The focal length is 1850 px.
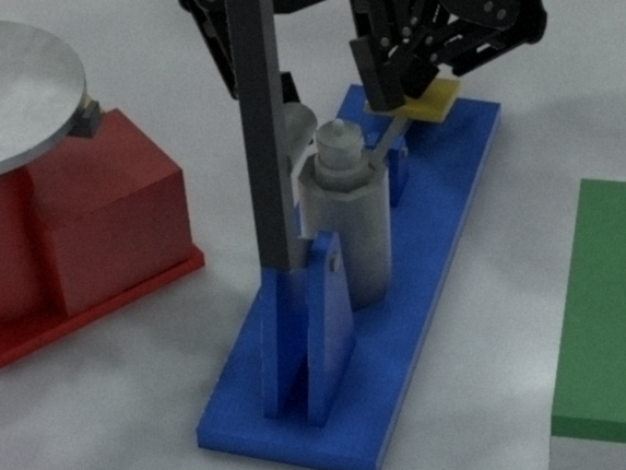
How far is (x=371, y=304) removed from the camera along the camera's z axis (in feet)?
2.619

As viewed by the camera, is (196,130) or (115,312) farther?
(196,130)

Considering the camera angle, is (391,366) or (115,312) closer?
(391,366)

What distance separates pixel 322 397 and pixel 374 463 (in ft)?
0.110

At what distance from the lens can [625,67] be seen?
0.934 meters

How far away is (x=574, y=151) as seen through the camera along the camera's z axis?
88.7 centimetres

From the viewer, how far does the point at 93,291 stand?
80.9 centimetres

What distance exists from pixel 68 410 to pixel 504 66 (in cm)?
30.4

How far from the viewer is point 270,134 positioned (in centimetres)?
64.0

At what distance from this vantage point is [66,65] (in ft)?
2.524

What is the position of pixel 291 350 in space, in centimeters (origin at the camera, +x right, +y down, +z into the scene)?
(-0.9, 4.7, 75.5)

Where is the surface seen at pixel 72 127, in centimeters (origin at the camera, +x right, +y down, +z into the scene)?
(-9.7, -4.4, 74.7)

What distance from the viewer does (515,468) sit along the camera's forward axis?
0.740 metres

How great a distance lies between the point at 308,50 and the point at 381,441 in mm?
285

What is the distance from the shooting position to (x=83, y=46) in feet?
3.200

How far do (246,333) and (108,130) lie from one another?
114 mm
